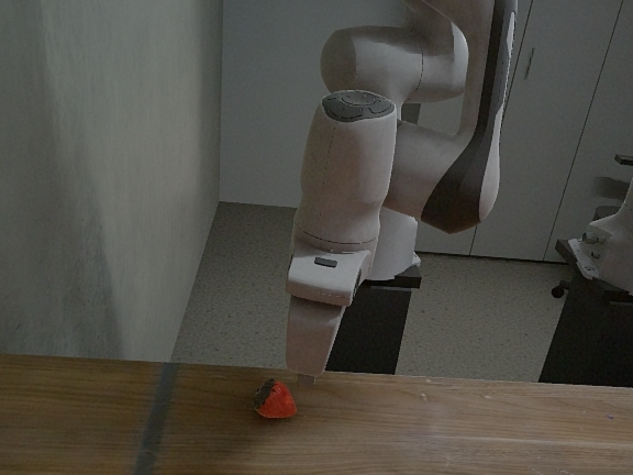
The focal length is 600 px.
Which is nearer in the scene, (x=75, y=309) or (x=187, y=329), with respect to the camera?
(x=75, y=309)

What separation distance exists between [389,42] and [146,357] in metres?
1.228

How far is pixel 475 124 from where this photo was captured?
1.908 ft

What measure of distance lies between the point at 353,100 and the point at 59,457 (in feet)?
1.502

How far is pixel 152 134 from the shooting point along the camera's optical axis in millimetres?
1592

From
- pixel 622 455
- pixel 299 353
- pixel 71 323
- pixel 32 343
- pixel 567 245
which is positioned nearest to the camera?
pixel 299 353

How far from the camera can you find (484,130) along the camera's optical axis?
0.578m

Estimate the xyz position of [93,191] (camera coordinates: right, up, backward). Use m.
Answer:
(-0.413, 0.085, -1.134)

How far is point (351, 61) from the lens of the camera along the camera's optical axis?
2.665 ft

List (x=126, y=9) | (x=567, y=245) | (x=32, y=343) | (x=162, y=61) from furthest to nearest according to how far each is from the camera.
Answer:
(x=162, y=61) → (x=126, y=9) → (x=567, y=245) → (x=32, y=343)

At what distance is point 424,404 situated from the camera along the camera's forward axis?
2.430ft

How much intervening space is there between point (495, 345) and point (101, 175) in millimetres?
1778

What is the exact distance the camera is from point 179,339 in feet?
7.358

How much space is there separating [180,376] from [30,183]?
352mm

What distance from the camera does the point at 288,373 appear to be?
768mm

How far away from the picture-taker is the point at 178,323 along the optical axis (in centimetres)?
226.0

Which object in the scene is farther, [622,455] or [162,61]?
[162,61]

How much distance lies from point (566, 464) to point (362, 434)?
235 millimetres

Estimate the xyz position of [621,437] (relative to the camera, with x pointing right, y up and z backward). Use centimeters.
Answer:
(37.5, -24.5, -72.2)

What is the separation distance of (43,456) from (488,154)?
53.6cm

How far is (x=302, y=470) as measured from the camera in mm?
629

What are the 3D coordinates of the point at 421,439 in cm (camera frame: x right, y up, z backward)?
(12.1, -23.2, -68.5)

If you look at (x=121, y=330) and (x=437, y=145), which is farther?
(x=121, y=330)
